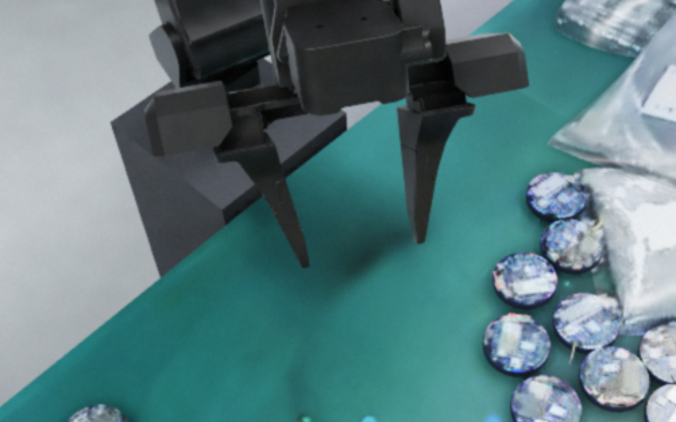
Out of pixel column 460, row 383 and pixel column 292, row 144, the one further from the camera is pixel column 292, row 144.
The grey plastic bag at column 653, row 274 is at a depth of 67 centimetres.
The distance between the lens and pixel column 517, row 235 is 71 centimetres.
